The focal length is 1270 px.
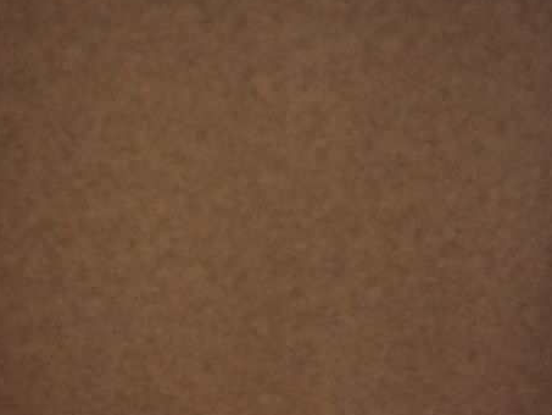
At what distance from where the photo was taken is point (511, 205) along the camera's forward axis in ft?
1.861

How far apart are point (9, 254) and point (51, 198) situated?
1.39 inches

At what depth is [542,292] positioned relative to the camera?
23.49 inches

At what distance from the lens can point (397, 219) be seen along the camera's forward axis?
0.566 metres

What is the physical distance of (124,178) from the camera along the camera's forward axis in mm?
544

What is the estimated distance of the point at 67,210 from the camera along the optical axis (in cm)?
55.0

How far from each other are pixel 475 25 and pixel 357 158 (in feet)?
0.252

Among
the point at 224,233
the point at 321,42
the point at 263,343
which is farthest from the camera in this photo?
the point at 263,343

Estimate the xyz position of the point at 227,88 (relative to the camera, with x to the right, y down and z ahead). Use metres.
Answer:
(-0.020, -0.049, 0.524)

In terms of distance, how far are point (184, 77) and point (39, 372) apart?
17.0 centimetres

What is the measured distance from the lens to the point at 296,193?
1.823ft

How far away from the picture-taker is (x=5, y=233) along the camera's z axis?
1.815ft

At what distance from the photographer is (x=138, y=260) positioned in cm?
56.9

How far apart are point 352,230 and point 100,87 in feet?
0.431

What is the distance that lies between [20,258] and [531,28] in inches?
9.50

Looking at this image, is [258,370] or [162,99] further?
[258,370]

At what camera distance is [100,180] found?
1.781 feet

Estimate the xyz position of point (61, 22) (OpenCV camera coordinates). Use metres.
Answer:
(-0.085, -0.073, 0.500)

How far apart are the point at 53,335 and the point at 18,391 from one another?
3.8 centimetres

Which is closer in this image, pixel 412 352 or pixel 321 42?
pixel 321 42

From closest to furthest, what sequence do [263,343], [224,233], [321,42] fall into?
[321,42], [224,233], [263,343]

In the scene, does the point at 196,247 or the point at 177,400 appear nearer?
the point at 196,247

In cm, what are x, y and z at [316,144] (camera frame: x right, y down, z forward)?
(1.7, -2.7, 54.2)
